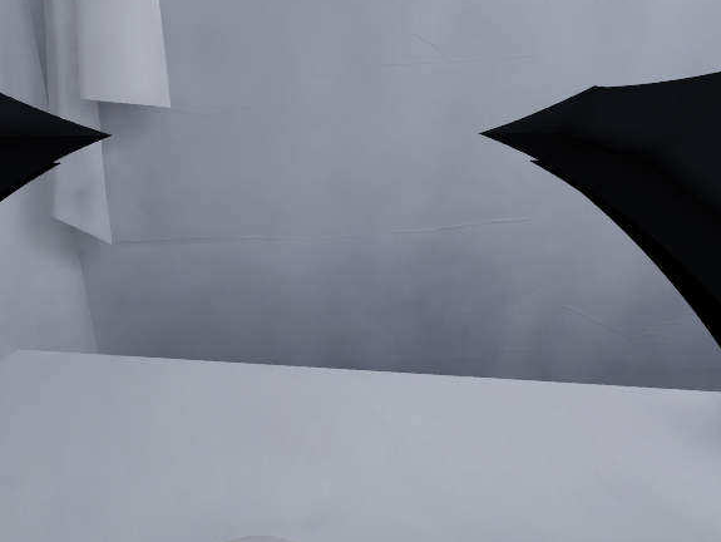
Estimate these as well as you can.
Give me the range from the camera to the point at <54, 180>.
A: 135.4 cm
B: 278.1 cm
C: 66.0 cm
D: 32.1 cm
Answer:
C
What distance is the point at <345, 90> from the camera at?
A: 106.6 cm
B: 73.7 cm
Answer:
B
Is the point at <54, 405> nearer the camera than the point at <329, 211> is?
A: No
B: Yes
Answer:
B
At what distance from the camera does the point at <673, 35> appear?
A: 44.0 cm
B: 127.0 cm
C: 74.8 cm
D: 215.7 cm
Answer:
C
Please tell me the depth of the point at <395, 517> as seen from the camera.
A: 38.3 cm
B: 64.1 cm
Answer:
A
